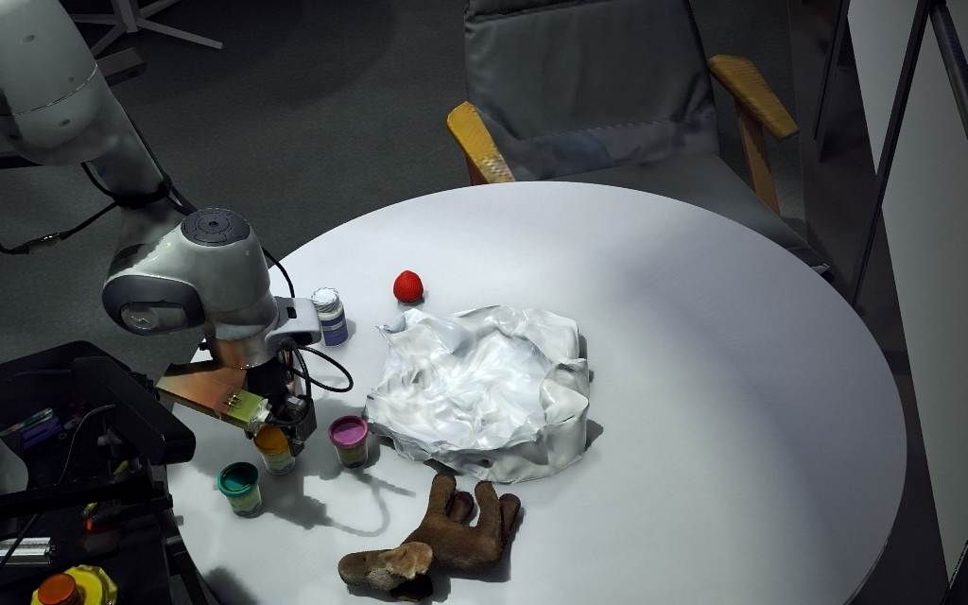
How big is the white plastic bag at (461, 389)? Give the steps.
Actual size ≈ 28.3 cm
Edges: (381, 381), (589, 403)
Size in pixels = √((589 − 381)² + (403 − 381)²) = 209 px
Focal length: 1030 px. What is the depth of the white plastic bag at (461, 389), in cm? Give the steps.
Depth = focal length × actual size ÷ size in pixels = 1030 × 28.3 ÷ 209 = 139.5 cm
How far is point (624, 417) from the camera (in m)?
1.39
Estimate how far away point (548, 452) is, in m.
1.30
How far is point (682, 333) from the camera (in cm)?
150.9
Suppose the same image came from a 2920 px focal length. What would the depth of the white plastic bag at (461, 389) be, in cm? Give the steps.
Depth = focal length × actual size ÷ size in pixels = 2920 × 28.3 ÷ 209 = 395.4 cm
